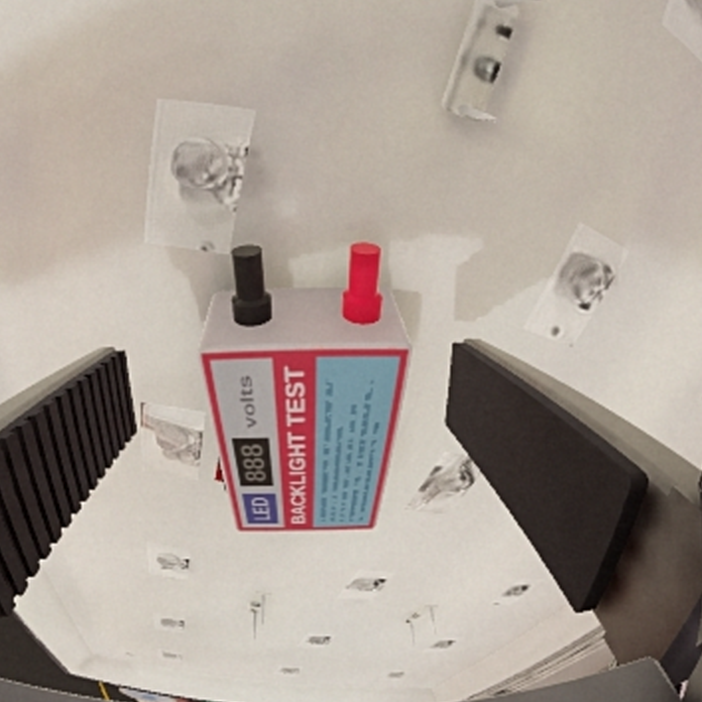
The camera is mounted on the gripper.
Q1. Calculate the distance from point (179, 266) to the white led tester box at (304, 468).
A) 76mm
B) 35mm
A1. A

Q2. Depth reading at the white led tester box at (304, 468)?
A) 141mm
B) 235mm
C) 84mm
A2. A

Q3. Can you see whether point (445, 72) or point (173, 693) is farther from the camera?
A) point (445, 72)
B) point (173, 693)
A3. B

